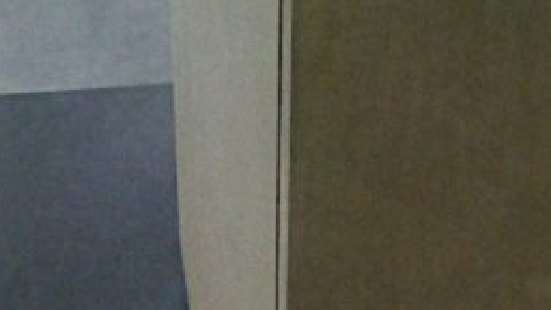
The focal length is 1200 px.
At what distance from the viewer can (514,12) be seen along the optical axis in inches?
15.05

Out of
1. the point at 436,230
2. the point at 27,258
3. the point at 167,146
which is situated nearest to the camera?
the point at 436,230

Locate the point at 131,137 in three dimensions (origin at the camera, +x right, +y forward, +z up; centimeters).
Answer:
(-20.5, 171.0, 2.5)

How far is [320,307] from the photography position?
0.44 metres

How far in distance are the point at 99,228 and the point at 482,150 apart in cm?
116.6

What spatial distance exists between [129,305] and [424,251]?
1.02 m

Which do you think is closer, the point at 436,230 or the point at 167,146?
the point at 436,230

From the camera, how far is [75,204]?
1.58 meters

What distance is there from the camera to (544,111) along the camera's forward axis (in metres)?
0.41

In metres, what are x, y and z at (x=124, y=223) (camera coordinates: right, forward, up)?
(-0.195, 1.546, -0.088)

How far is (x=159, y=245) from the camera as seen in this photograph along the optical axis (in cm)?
150.9

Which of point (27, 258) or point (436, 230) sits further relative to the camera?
point (27, 258)

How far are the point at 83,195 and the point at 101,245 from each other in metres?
0.11

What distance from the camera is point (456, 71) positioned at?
39.2 cm

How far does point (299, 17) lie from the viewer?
372 mm

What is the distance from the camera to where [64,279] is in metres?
1.45

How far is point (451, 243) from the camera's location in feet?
1.42

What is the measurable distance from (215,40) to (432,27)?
30.6 cm

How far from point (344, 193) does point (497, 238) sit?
64mm

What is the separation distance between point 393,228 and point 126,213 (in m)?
1.16

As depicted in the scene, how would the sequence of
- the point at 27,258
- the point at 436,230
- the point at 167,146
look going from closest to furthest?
the point at 436,230 → the point at 27,258 → the point at 167,146

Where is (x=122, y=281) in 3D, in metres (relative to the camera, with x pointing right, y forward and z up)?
(-0.185, 1.452, -0.152)

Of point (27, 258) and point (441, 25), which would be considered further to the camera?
point (27, 258)
